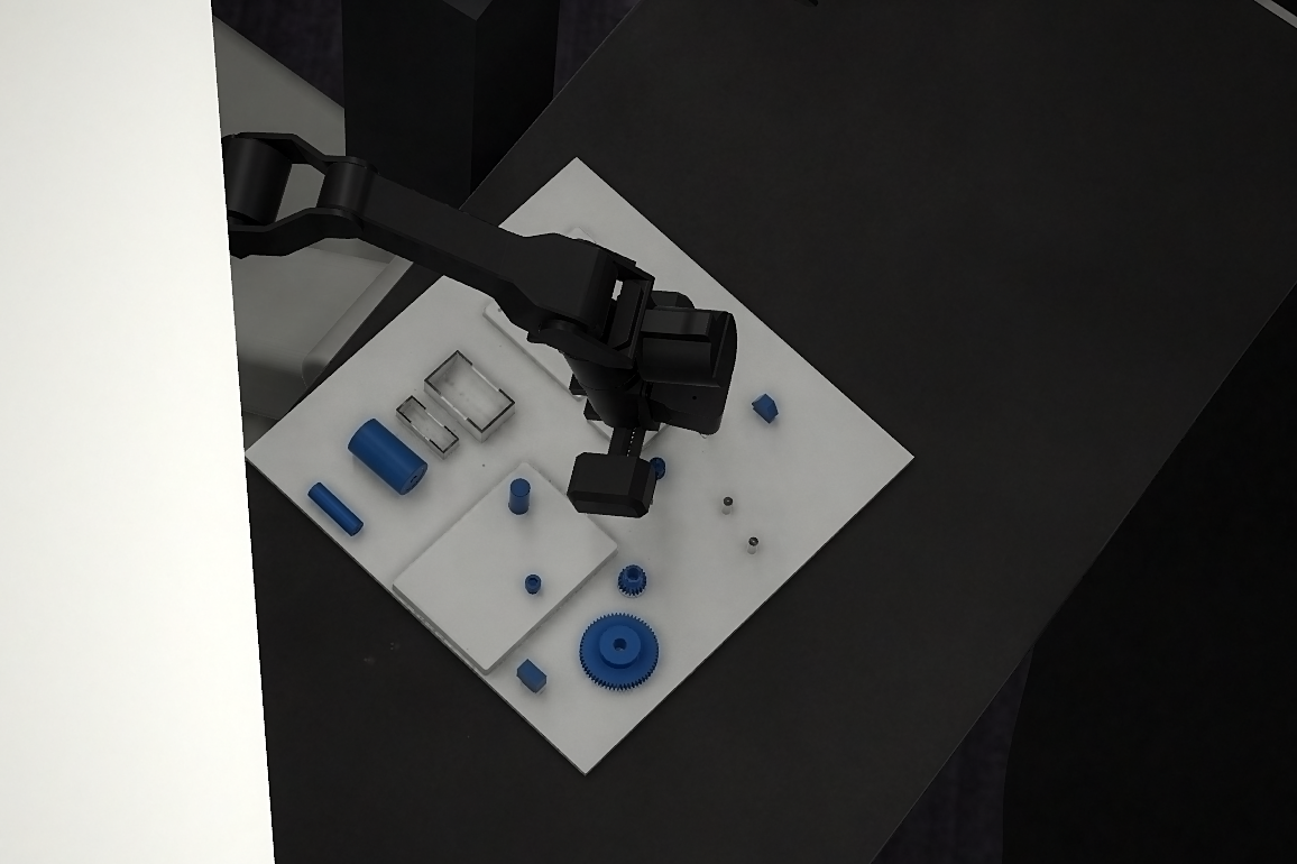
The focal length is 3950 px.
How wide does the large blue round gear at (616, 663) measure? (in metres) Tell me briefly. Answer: My estimate is 0.06 m.
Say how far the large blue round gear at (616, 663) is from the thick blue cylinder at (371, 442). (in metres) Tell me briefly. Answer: It comes to 0.27 m.
